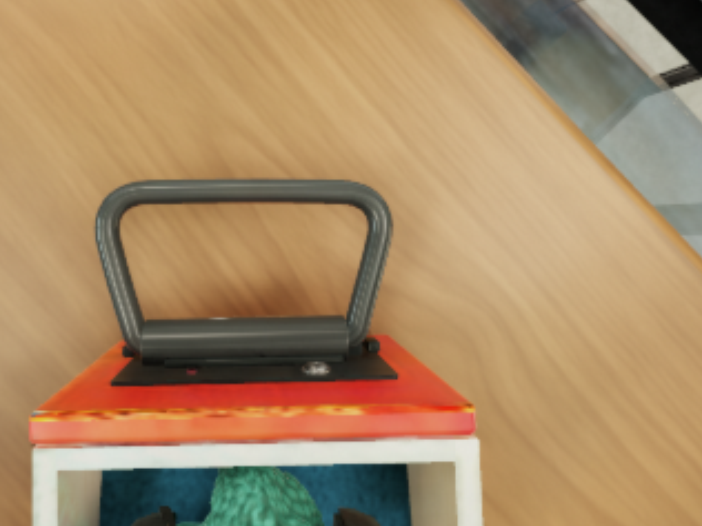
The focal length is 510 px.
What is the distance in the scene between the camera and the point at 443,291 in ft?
0.77

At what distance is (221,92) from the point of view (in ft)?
0.68

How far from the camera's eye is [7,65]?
7.33 inches

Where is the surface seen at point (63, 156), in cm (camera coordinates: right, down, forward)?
(-12.8, -4.7, 19.5)

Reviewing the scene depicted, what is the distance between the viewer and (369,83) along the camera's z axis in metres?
0.22

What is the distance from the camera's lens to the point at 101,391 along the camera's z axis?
14.1cm

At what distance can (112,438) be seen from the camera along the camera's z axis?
126mm

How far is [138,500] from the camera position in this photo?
162 mm

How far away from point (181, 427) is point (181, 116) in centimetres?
13.3

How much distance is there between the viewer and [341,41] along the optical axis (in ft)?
0.71

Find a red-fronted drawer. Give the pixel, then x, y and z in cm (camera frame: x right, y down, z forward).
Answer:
(376,418), at (0.2, 3.8, 14.0)

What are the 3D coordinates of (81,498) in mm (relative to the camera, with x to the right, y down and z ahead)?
(-82, 67, 142)

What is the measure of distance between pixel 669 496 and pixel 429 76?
0.20 meters

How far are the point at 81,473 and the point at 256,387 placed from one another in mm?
56
